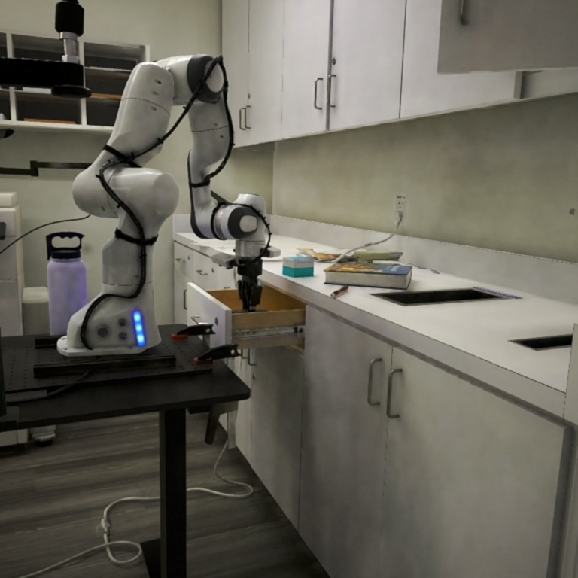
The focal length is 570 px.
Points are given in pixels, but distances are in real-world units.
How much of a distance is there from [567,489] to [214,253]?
6.010 feet

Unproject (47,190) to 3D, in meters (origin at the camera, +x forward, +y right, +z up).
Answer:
(2.943, -1.249, 0.513)

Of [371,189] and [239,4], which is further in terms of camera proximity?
[239,4]

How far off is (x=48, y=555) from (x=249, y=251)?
114.0cm

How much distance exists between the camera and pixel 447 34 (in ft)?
3.133

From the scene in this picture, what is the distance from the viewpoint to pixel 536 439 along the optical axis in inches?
33.89

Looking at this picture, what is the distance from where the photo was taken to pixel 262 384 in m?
1.980

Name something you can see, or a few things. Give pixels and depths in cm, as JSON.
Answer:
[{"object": "cabinet door", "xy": [439, 503], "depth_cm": 108.6}, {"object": "blue book", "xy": [369, 272], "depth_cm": 160.9}]

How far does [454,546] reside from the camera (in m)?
1.053

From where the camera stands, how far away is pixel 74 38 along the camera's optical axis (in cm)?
58.5

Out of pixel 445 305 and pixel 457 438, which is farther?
pixel 445 305

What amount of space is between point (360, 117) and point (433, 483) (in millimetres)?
1175

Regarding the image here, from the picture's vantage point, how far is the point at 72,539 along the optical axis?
1.844 meters

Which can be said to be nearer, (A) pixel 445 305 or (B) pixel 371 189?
(A) pixel 445 305

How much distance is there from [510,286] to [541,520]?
3.041 feet

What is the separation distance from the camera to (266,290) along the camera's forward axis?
199.2 centimetres

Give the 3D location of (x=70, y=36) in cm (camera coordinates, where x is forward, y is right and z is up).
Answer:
(58.1, -22.4, 25.8)

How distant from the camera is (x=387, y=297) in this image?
152.5cm
